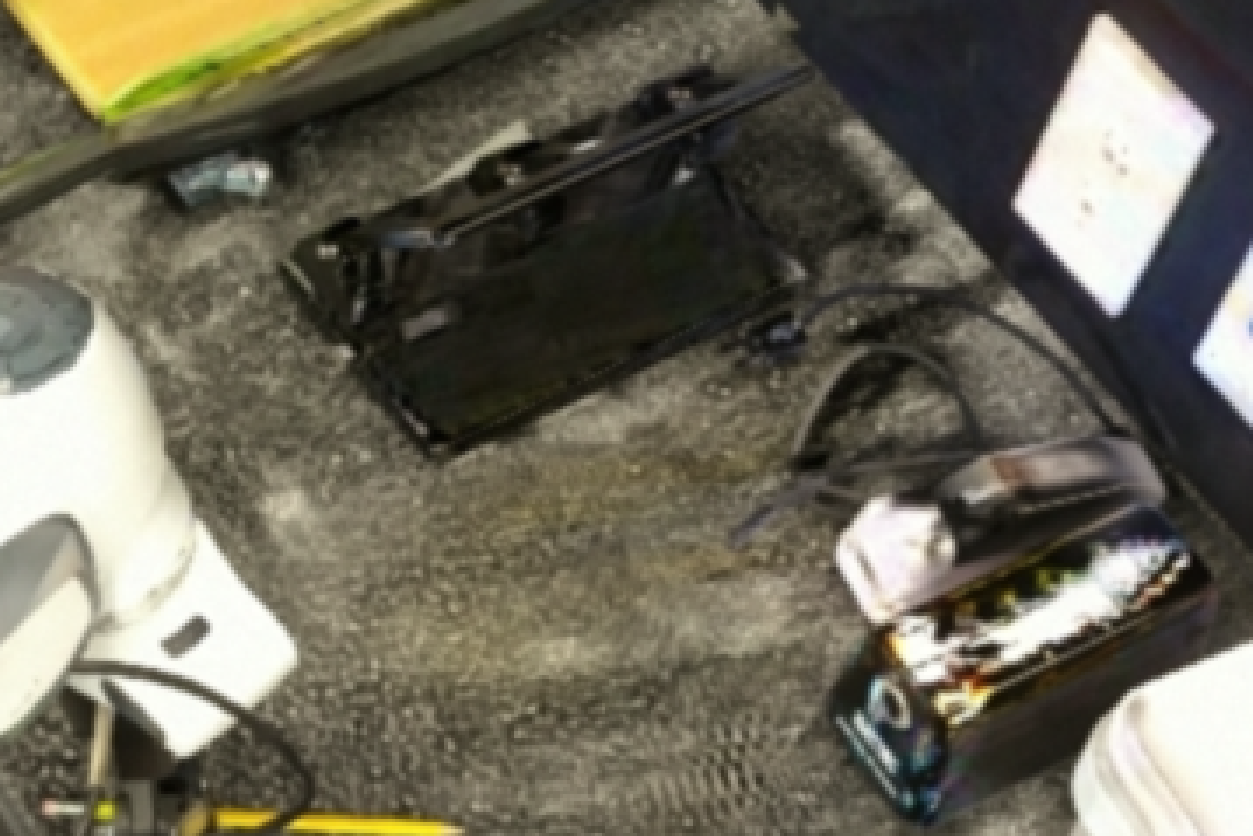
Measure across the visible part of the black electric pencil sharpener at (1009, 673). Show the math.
True span ~ 19.1 cm
Opposite edges: (851, 752), (1210, 573)
Apparent span = sqrt((1210 - 851)**2 + (752 - 573)**2) = 401 px
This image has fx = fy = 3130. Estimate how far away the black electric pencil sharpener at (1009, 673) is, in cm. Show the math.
Depth = focal length * true span / apparent span = 3130 * 19.1 / 401 = 149.1 cm
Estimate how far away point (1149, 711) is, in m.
1.278
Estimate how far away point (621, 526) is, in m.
1.608
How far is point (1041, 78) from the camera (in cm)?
161.8
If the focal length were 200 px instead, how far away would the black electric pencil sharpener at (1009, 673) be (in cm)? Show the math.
Depth = focal length * true span / apparent span = 200 * 19.1 / 401 = 9.5 cm
